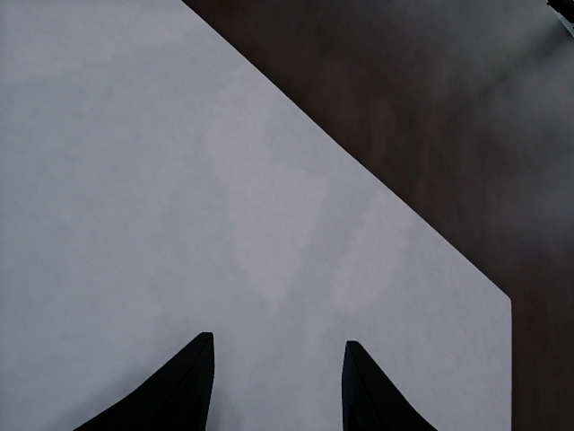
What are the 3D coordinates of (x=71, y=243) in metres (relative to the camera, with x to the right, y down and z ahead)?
(-0.065, 0.009, 0.127)

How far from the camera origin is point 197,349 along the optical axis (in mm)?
93

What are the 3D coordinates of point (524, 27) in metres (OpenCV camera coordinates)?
(0.312, -0.247, 0.553)

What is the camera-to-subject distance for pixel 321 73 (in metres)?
0.244

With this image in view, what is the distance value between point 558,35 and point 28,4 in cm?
75.1

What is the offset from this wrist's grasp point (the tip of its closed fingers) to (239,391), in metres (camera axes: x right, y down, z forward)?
(-0.014, 0.023, 0.032)

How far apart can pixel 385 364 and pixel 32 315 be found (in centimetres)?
13.6

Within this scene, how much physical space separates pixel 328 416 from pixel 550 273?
24.6 cm

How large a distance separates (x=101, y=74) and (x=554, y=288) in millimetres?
327

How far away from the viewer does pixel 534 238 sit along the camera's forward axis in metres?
0.325

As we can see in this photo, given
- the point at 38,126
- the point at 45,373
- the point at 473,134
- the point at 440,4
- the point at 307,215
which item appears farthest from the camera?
the point at 440,4

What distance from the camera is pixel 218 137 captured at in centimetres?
17.6

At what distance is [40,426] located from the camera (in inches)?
4.21

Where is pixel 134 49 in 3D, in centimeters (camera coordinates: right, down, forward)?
(-6.1, -6.6, 16.8)

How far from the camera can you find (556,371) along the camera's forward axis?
0.268 meters

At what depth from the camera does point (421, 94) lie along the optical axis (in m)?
0.307

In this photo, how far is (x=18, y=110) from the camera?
133 millimetres

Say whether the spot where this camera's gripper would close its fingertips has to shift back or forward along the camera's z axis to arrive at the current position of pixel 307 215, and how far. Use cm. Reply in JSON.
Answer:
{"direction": "forward", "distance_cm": 8.1}

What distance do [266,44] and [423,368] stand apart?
18.1 centimetres

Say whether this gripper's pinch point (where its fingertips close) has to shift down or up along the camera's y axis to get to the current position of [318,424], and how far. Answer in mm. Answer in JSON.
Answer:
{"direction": "down", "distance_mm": 40}

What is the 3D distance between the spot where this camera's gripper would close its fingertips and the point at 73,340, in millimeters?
59

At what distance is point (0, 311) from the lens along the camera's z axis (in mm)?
111

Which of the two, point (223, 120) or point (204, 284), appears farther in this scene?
point (223, 120)

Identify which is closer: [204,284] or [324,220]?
[204,284]

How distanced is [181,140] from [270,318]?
7.7 cm

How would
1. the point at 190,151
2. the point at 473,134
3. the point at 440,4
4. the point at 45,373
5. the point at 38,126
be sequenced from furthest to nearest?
1. the point at 440,4
2. the point at 473,134
3. the point at 190,151
4. the point at 38,126
5. the point at 45,373

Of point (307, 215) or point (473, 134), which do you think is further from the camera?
point (473, 134)
